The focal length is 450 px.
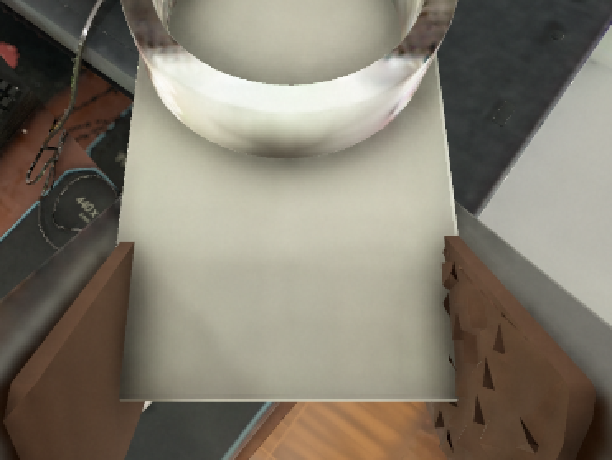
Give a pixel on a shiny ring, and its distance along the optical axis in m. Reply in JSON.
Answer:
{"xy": [258, 124], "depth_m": 0.055}

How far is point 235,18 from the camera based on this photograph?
0.071 metres

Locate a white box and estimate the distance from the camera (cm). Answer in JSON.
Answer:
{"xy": [348, 272], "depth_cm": 5.9}

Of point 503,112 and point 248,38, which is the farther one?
point 503,112

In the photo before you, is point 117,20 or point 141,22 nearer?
point 141,22

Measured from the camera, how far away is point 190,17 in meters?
0.070

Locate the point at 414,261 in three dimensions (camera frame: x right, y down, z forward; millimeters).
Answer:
(14, 4, 61)

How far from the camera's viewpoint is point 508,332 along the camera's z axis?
1.75 inches

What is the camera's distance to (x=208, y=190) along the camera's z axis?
0.062m

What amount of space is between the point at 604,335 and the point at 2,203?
0.748m

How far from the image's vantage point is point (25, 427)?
0.034 m

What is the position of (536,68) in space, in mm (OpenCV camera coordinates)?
(97, -68, 202)

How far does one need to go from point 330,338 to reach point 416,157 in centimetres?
2.8

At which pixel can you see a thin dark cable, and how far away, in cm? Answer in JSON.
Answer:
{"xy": [86, 32], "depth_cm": 19.4}

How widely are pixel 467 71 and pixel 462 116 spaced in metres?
0.022

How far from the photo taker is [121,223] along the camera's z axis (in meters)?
0.059

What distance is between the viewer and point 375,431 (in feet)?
4.066

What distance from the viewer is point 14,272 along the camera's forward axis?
1.922 feet

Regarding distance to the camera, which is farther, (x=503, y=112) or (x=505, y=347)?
(x=503, y=112)

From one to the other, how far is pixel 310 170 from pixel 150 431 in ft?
1.870
